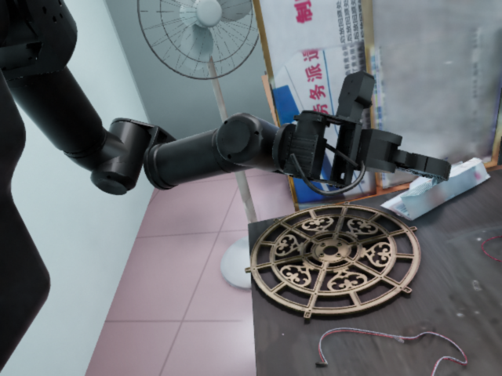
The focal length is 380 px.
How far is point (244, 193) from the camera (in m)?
1.582
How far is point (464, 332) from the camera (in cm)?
44.9
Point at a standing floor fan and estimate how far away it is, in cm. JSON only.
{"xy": [199, 42], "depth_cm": 121.6}
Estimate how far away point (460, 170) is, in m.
0.649
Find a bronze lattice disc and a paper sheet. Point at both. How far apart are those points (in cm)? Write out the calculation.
Bronze lattice disc: at (378, 276), depth ~ 54.6 cm
Paper sheet: at (467, 171), depth ~ 68.5 cm
Gap across the image ~ 25.8 cm
Depth gap = 68.5 - 54.6 = 13.9 cm
Total distance = sqrt(gap across the image**2 + depth gap**2) = sqrt(25.8**2 + 13.9**2) = 29.3 cm
